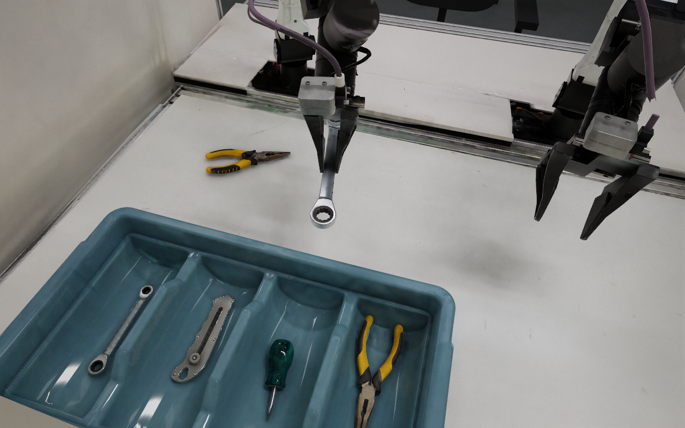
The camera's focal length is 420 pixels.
Measured from the camera, the silver utility knife at (192,363) is 567 mm away.
The image puts pixel (473,228) at a depth of 756 mm.
The yellow black pliers at (368,400) sit 545 mm from the camera.
